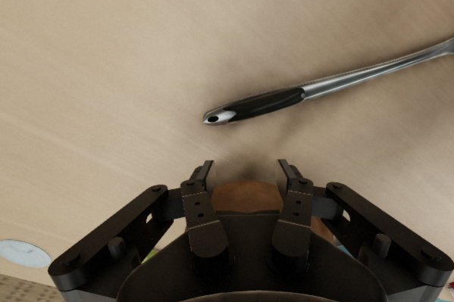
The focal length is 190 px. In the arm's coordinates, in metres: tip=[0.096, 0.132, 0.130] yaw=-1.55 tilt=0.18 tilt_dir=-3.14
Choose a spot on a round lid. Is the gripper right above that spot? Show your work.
Round lid: at (26, 249)
Spot straight below the gripper: (244, 144)
Offset right in the image ≈ -0.347 m
Offset up in the image ≈ -0.178 m
Image right, in the arm's axes = (cos(yaw), sin(yaw)) = (cos(-1.55), sin(-1.55)) = (0.021, -1.000)
Image up, in the arm's axes = (-sin(yaw), cos(yaw)) = (1.000, 0.021)
Move = offset right × image right + offset up × image up = -0.347 × (0.021, -1.000) + (-0.178) × (1.000, 0.021) = (-0.185, 0.343) m
Target = tip + move = (0.096, 0.132) + (-0.185, 0.343) = (-0.089, 0.475) m
Length of the move = √((-0.185)² + 0.343²) = 0.390 m
Lined up (within 0.02 m)? 0.390 ≥ 0.02, so no
